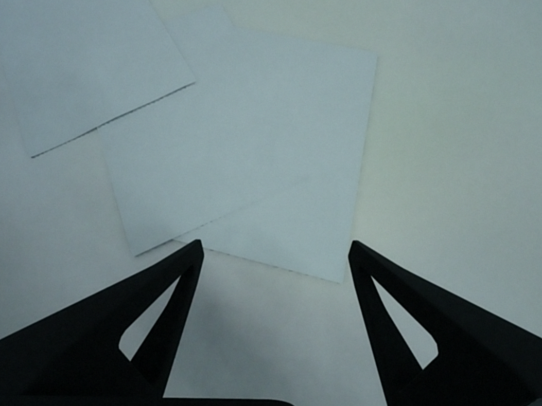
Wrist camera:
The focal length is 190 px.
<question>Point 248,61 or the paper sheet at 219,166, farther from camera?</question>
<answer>Point 248,61.</answer>
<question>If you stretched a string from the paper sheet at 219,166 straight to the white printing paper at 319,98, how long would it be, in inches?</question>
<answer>~5.9 inches.</answer>
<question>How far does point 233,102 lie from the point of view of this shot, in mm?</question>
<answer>~239 millimetres.</answer>
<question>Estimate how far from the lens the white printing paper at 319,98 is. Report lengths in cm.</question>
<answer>~23.7 centimetres.</answer>
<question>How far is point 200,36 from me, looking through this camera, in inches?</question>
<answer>~10.6 inches.</answer>
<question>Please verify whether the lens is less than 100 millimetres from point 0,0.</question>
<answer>No.</answer>
